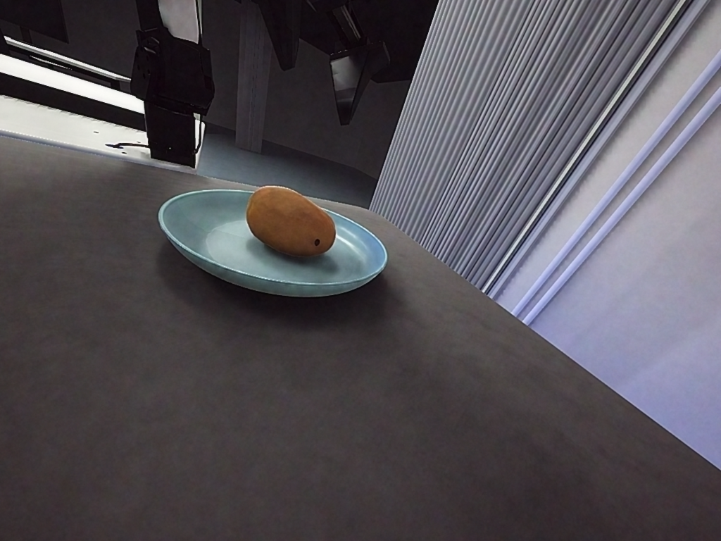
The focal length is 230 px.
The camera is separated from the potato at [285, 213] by 19.3 centimeters.
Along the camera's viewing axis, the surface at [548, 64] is 80.6 centimeters out.
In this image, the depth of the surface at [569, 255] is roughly 75.5 centimeters.
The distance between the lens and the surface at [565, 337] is 76.1 centimeters.
